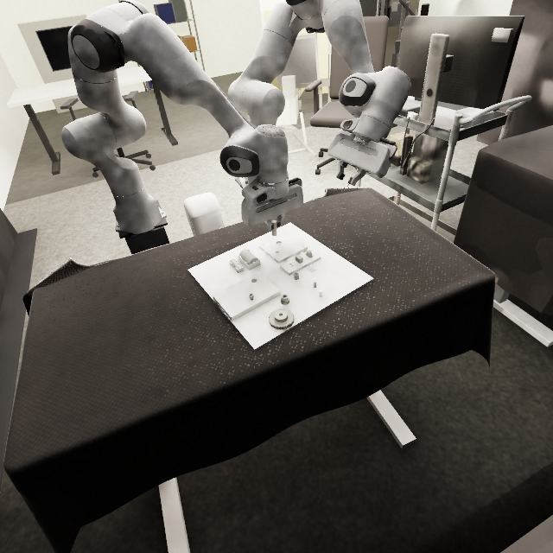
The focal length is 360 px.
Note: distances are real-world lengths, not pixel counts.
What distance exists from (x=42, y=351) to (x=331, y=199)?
1017 mm

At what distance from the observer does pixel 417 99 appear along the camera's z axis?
210.2cm

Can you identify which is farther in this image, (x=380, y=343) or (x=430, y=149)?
(x=430, y=149)

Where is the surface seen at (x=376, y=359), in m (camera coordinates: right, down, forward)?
(0.259, 0.214, 0.940)

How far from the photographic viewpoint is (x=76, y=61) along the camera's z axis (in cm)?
89.7

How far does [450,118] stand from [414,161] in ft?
0.887

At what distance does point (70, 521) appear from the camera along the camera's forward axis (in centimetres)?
81.3

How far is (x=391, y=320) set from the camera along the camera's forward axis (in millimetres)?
878

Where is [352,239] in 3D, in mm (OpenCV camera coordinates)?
(240, -115, 1138)

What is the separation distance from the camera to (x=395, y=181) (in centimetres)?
211.5

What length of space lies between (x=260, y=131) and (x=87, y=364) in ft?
2.291

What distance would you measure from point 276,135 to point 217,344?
531mm

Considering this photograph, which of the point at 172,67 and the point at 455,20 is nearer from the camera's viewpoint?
the point at 172,67

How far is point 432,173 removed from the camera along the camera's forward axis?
206.1cm

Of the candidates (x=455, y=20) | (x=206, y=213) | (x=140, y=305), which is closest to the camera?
(x=140, y=305)

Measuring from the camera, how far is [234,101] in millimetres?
1263

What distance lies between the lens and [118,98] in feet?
3.341

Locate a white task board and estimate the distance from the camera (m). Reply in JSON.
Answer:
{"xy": [341, 276], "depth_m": 1.002}
